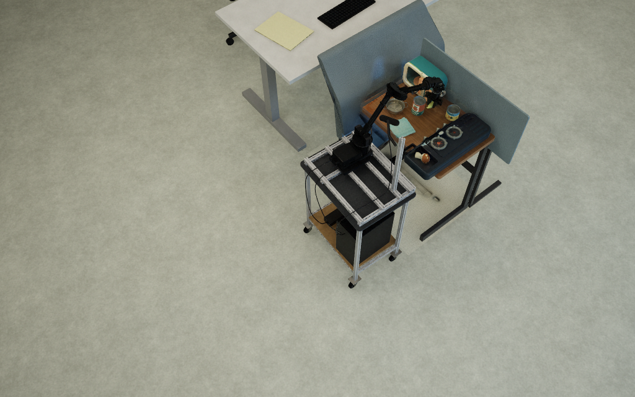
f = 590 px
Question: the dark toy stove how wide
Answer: 20 cm

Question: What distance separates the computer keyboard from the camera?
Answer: 347 cm

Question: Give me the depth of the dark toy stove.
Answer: 294 cm

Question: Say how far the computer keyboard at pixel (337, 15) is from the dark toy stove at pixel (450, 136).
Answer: 109 cm

